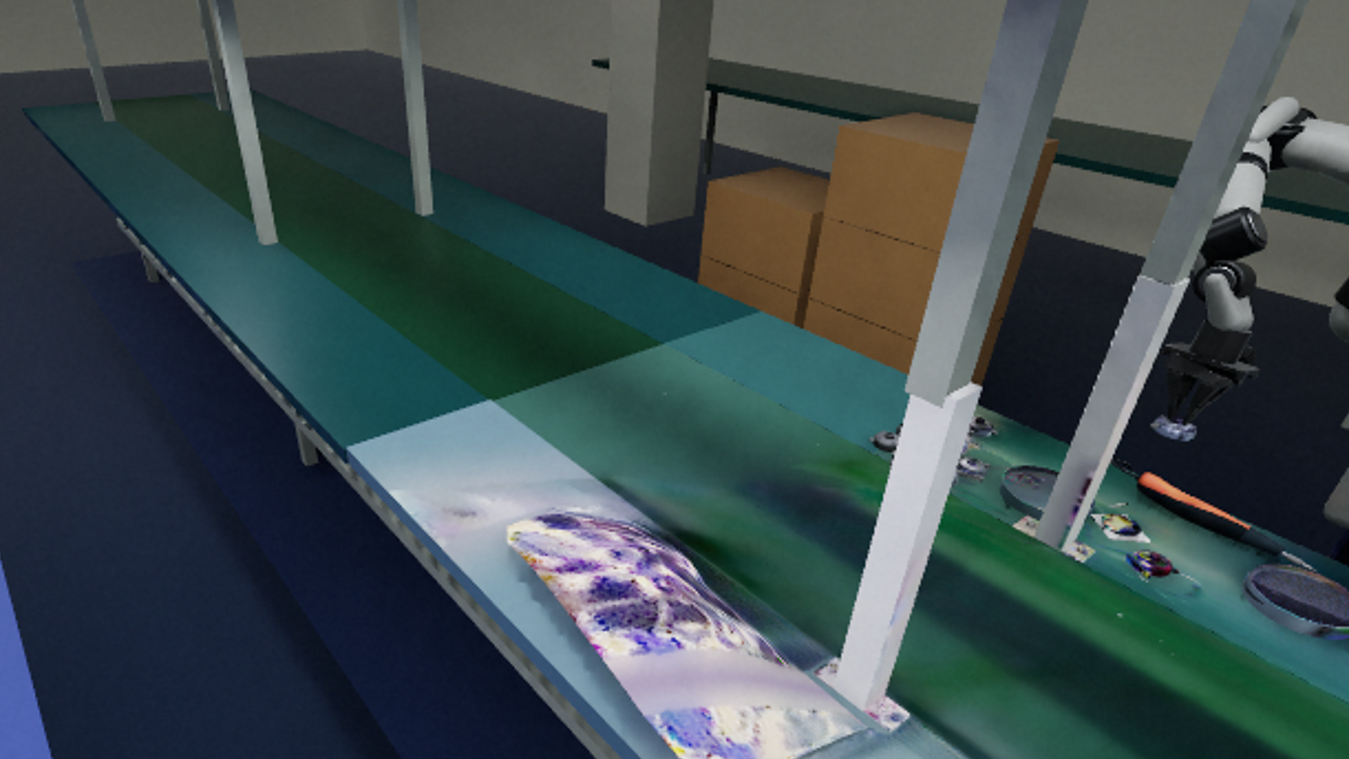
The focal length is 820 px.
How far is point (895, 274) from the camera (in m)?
2.871
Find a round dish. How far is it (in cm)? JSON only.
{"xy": [1305, 599], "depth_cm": 113.5}
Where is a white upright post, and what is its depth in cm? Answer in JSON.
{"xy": [1111, 396], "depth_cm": 110.3}
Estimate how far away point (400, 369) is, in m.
1.688
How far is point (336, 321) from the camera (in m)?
1.885
